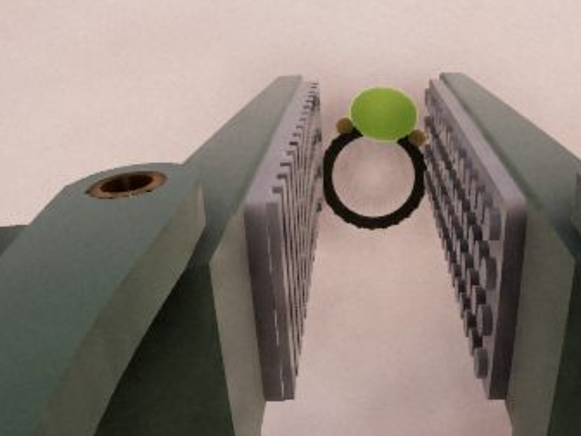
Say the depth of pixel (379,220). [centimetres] About 12.4 centimetres.
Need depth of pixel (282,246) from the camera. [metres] About 0.061 metres.
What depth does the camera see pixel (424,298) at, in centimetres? About 14.2 centimetres.
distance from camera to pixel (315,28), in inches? About 5.7 inches.
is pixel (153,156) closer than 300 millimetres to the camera Yes.
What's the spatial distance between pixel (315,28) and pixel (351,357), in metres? About 0.075 metres.
